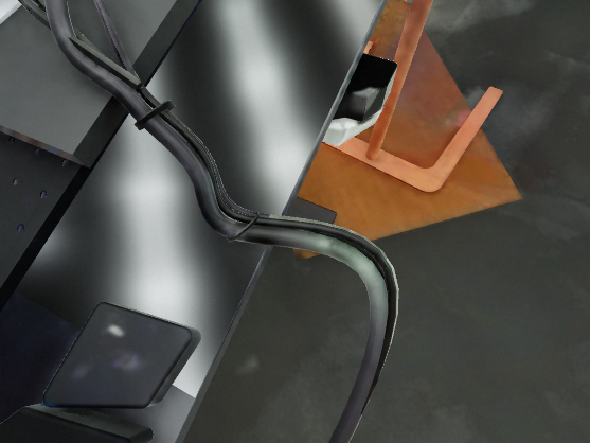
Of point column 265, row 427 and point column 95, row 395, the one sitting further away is point column 265, row 427.
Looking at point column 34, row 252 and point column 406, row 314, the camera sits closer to point column 34, row 252.
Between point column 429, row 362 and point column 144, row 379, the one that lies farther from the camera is point column 429, row 362.
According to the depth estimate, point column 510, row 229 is 102.4 centimetres from the camera.
